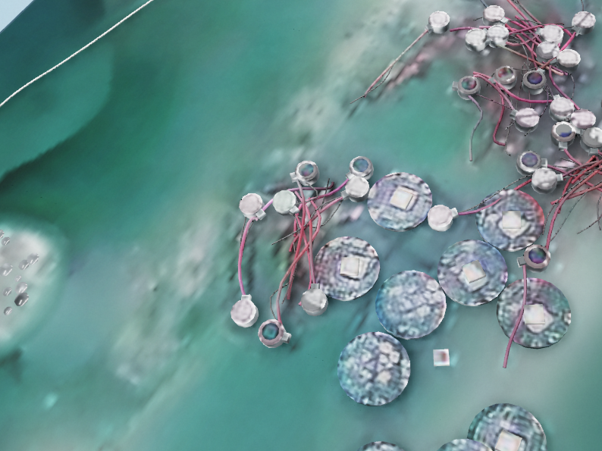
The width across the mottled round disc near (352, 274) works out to 0.8 inches.
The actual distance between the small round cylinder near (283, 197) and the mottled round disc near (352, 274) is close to 1.4 inches.
